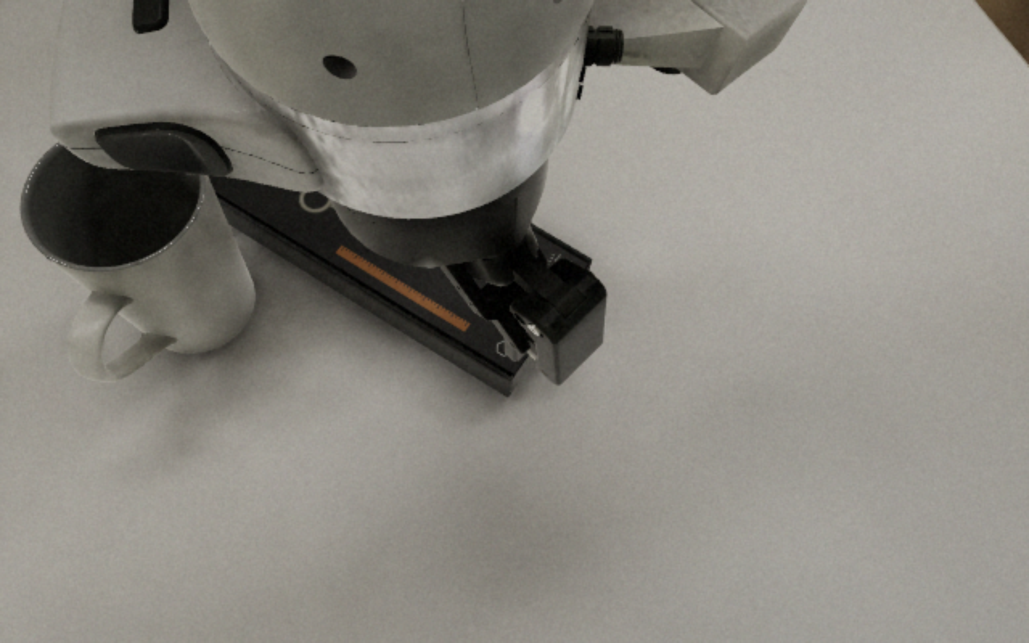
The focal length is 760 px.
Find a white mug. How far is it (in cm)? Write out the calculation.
Pixel: (188, 272)
Edges: (63, 270), (224, 214)
Apparent size = √((224 − 63)² + (270 − 214)²) = 170 px
Actual size ≈ 7.9 cm
Depth = focal length × actual size / apparent size = 760 × 7.9 / 170 = 35.3 cm
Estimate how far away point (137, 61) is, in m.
0.172
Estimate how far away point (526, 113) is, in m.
0.164
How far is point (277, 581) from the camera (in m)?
0.418
